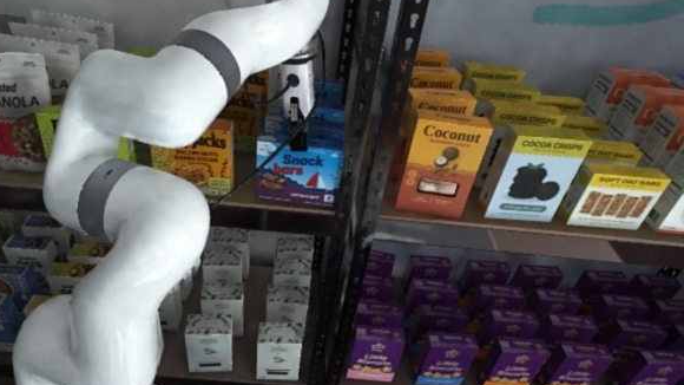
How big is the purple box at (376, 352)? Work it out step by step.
Actual span ≈ 14.2 cm
Edges: (349, 350), (400, 355)
Span in pixels = √((400 - 349)² + (355 - 350)²) = 51 px
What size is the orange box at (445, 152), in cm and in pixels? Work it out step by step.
Actual span ≈ 21.1 cm
Edges: (430, 213), (455, 113)
Span in pixels = √((455 - 430)² + (213 - 113)²) = 103 px
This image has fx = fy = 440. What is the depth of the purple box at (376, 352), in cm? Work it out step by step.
Distance = focal length · actual span / span in pixels = 440 · 14.2 / 51 = 122.5 cm
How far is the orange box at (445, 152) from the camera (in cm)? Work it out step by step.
Distance = focal length · actual span / span in pixels = 440 · 21.1 / 103 = 90.1 cm
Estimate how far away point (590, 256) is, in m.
0.927
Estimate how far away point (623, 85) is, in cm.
108.2
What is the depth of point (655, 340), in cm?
129.5
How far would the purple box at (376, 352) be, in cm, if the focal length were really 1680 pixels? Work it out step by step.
Distance = focal length · actual span / span in pixels = 1680 · 14.2 / 51 = 467.8 cm
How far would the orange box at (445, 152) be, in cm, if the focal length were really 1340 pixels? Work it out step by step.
Distance = focal length · actual span / span in pixels = 1340 · 21.1 / 103 = 274.5 cm
